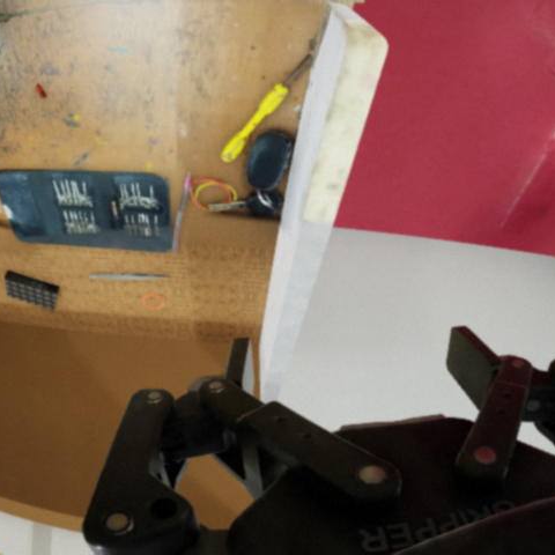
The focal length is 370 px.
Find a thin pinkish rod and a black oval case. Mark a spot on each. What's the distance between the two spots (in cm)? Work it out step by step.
Thin pinkish rod: pixel (182, 204), depth: about 35.7 cm
Black oval case: pixel (279, 150), depth: about 31.1 cm
Gap in the image plane: about 11.0 cm
Depth gap = 35.7 - 31.1 = 4.6 cm
Total distance = sqrt(gap in the image plane^2 + depth gap^2) = sqrt(11.0^2 + 4.6^2) = 11.9 cm
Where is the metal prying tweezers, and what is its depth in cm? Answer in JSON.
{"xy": [102, 275], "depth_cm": 42.9}
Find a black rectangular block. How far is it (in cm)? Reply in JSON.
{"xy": [28, 289], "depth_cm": 42.3}
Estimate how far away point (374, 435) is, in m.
0.086
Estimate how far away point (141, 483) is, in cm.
6.4
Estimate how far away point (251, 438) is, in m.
0.083
